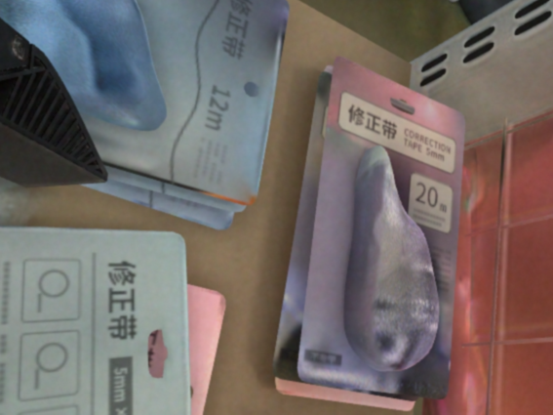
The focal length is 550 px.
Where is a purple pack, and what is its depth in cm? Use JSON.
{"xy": [359, 336], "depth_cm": 22.6}
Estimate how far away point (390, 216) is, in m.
0.241
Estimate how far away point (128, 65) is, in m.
0.192
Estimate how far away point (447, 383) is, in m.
0.261
